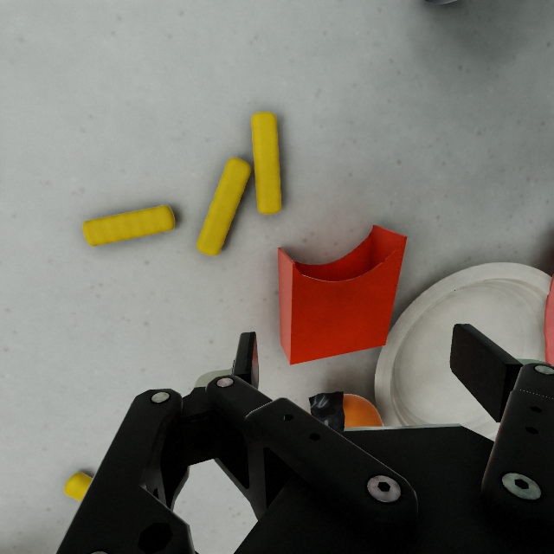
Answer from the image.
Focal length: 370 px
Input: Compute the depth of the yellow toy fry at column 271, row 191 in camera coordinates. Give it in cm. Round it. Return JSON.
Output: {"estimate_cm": 20}
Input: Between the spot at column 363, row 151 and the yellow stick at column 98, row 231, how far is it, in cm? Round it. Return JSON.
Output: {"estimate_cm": 15}
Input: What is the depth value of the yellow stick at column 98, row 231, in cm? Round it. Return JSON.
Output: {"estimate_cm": 19}
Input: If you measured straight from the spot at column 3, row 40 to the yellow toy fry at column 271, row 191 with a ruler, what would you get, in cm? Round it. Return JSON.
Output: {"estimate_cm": 14}
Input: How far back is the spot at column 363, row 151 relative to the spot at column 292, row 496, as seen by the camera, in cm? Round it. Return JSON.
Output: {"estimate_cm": 14}
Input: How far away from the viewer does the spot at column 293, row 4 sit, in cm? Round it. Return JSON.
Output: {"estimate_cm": 19}
